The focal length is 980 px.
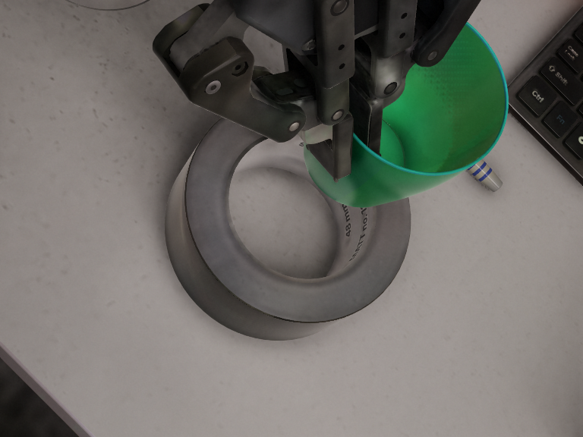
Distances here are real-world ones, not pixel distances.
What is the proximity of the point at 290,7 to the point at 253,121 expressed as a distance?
0.143ft

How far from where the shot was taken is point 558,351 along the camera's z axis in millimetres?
566

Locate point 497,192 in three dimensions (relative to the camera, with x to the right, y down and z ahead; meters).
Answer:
(0.123, -0.016, 0.585)

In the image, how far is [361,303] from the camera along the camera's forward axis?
0.48 metres

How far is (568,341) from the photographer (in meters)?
0.57

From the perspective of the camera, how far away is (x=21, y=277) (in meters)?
0.48

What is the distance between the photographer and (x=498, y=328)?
558 mm

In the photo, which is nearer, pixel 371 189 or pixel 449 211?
pixel 371 189

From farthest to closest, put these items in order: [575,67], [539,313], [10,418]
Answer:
[10,418] > [575,67] > [539,313]

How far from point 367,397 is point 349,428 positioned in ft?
0.06

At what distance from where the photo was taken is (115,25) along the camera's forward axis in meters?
0.54

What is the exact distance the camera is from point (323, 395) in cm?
51.3

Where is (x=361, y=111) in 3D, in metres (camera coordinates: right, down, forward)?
(0.026, -0.040, 0.368)

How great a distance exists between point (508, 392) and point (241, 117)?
29.9cm

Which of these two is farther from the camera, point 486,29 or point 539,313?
point 486,29

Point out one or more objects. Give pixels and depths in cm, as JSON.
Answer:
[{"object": "marker", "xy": [479, 171], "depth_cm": 57.3}, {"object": "tape roll", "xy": [362, 242], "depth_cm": 49.9}]

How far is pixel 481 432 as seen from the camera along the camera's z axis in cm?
53.6

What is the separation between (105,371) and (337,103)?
0.21 metres
